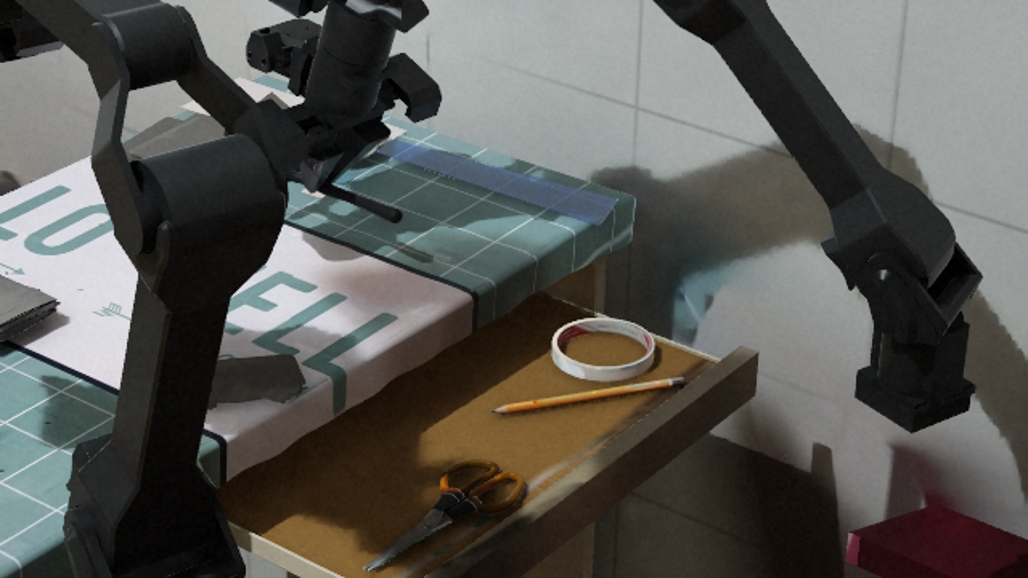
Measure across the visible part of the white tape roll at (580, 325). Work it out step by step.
Physical size ≈ 8.4 cm
Opposite edges: (552, 350), (653, 350)
Size in pixels = 653 − 552 = 101 px
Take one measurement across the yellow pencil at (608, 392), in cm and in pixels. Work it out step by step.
Physical size ≈ 16.8 cm
Opposite edges: (489, 412), (685, 380)
Size in pixels = √((685 − 489)² + (412 − 380)²) = 199 px
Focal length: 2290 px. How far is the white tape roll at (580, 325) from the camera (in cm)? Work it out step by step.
Depth = focal length × physical size ÷ size in pixels = 2290 × 8.4 ÷ 101 = 190.5 cm
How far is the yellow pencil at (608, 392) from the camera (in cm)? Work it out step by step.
Depth = focal length × physical size ÷ size in pixels = 2290 × 16.8 ÷ 199 = 193.3 cm
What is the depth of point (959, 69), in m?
1.805
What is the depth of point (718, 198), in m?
2.003
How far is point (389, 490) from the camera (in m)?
1.750
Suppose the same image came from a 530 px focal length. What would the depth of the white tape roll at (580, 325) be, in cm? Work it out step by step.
Depth = focal length × physical size ÷ size in pixels = 530 × 8.4 ÷ 101 = 44.1 cm
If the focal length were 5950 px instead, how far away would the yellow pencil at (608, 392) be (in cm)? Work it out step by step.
Depth = focal length × physical size ÷ size in pixels = 5950 × 16.8 ÷ 199 = 502.3 cm
